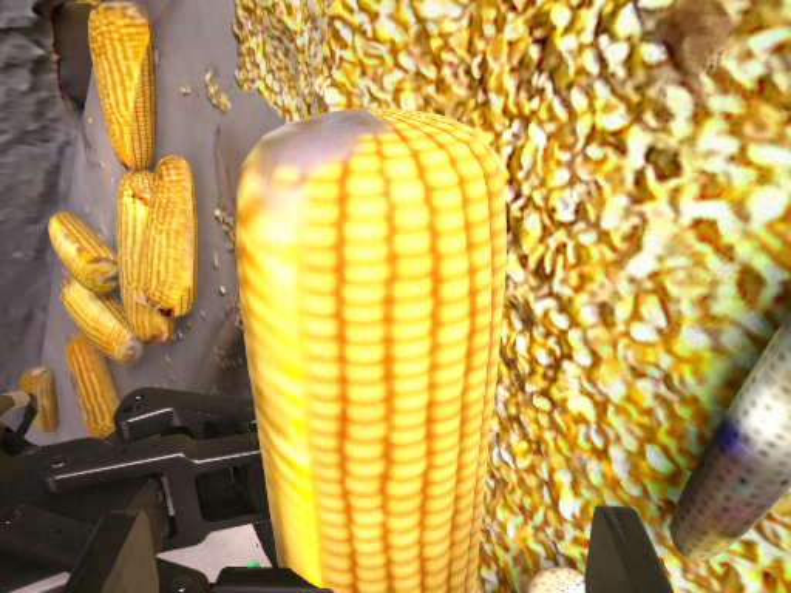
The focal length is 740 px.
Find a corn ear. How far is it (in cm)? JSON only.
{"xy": [329, 244], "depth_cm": 13.3}
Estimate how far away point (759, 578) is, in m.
0.292
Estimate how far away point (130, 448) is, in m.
0.223
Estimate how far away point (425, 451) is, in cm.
15.4
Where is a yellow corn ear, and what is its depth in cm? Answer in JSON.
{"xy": [108, 20], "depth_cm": 64.9}
